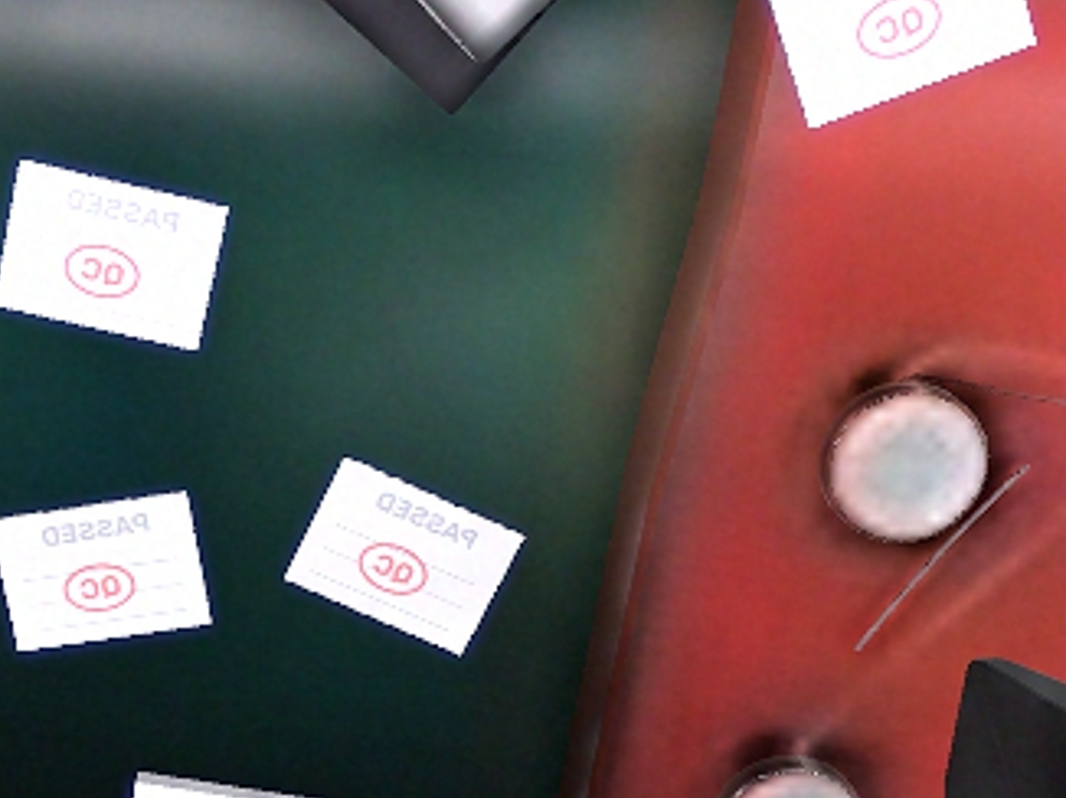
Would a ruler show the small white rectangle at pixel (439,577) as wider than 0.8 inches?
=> yes
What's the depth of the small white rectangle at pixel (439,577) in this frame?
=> 368 millimetres
